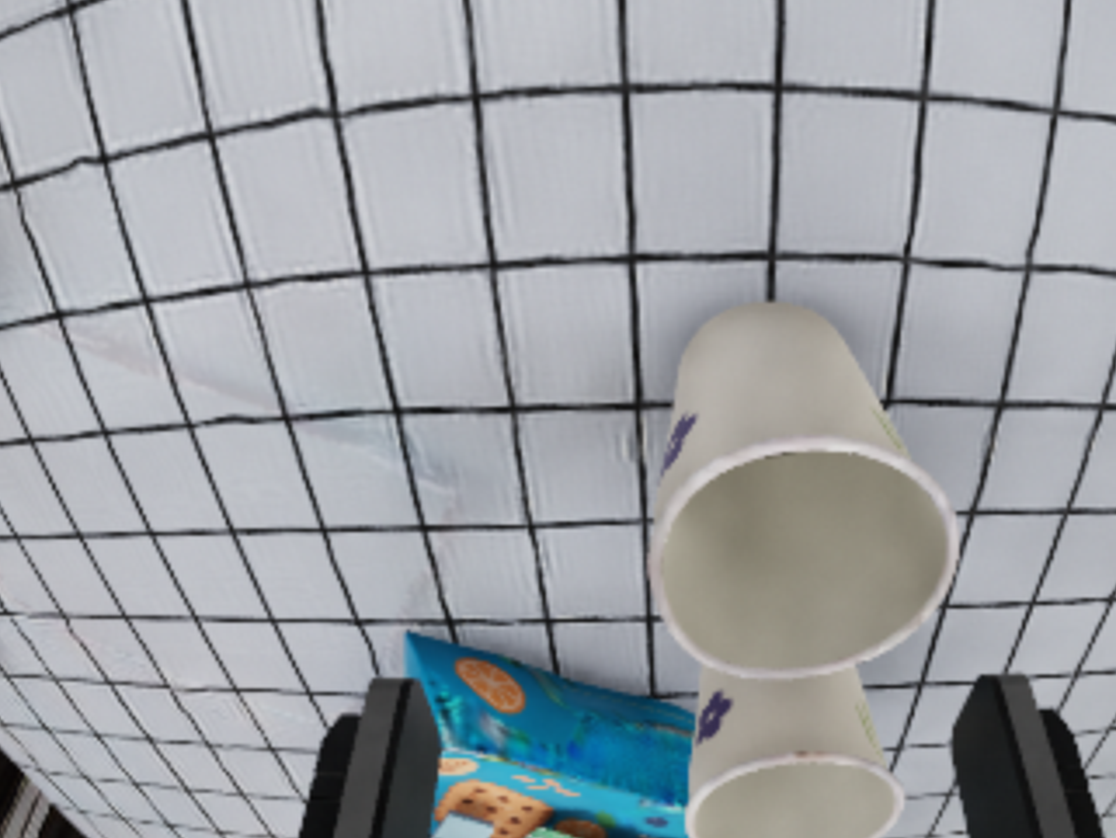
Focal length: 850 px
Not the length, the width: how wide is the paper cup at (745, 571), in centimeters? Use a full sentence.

A grasp on the paper cup at (745, 571) requires a jaw opening of about 6.4 cm.

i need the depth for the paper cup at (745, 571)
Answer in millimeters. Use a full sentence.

Relative to the camera, the paper cup at (745, 571) sits at a depth of 228 mm.

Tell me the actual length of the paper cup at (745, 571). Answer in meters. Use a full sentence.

The maximum extent of the paper cup at (745, 571) is roughly 0.091 m.

